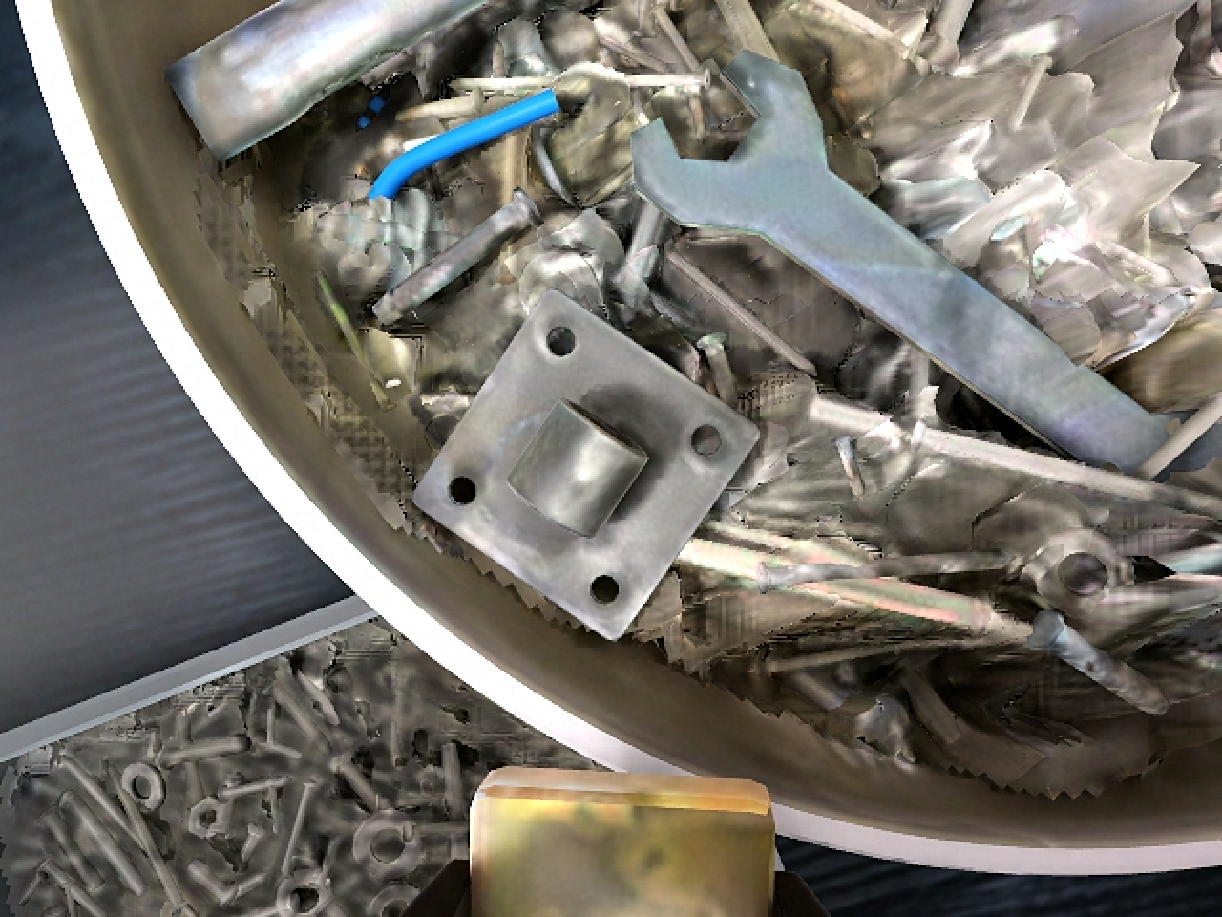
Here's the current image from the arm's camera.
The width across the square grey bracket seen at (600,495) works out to 36 millimeters.
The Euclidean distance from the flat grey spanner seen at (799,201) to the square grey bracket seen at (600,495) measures 47 millimeters.
